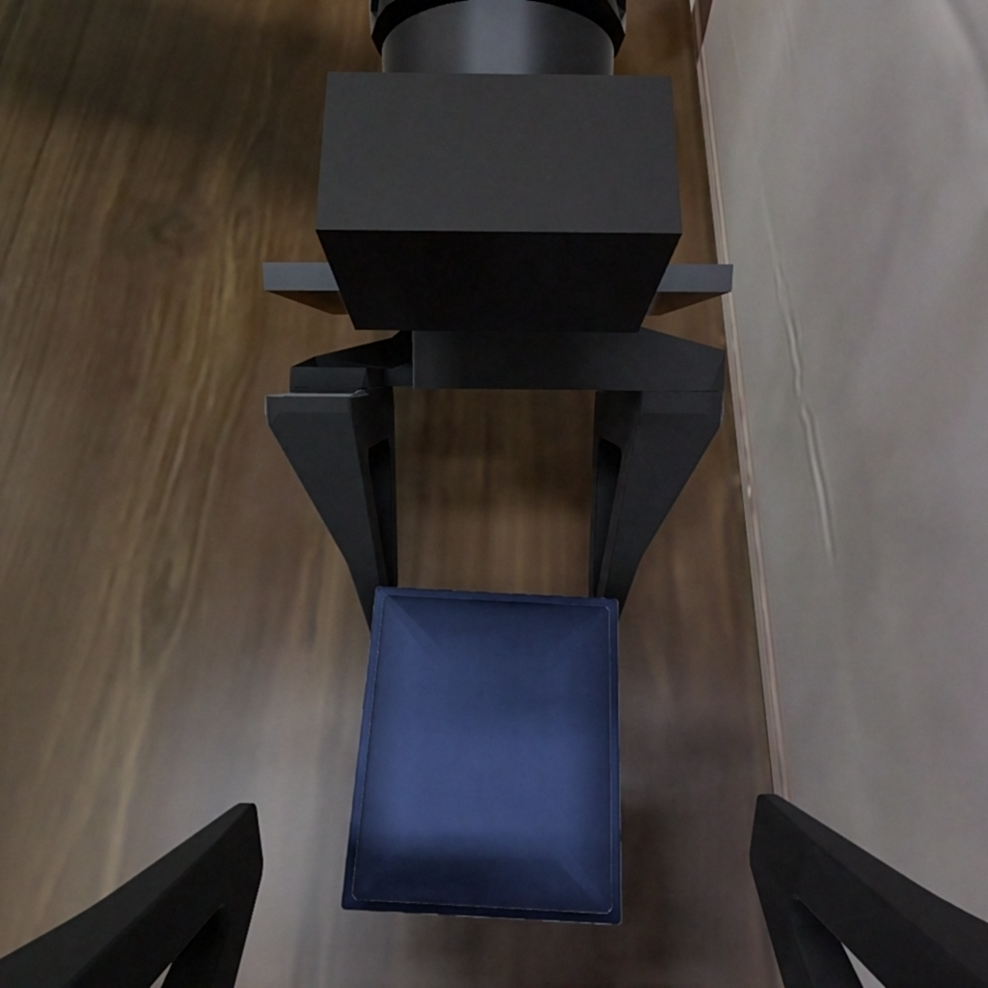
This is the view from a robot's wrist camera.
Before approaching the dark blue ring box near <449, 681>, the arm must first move 0.4 inches to the left and 0.2 inches up.
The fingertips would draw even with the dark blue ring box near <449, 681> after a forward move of 1.5 inches.
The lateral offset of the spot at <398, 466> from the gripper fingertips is 1.6 inches to the left.
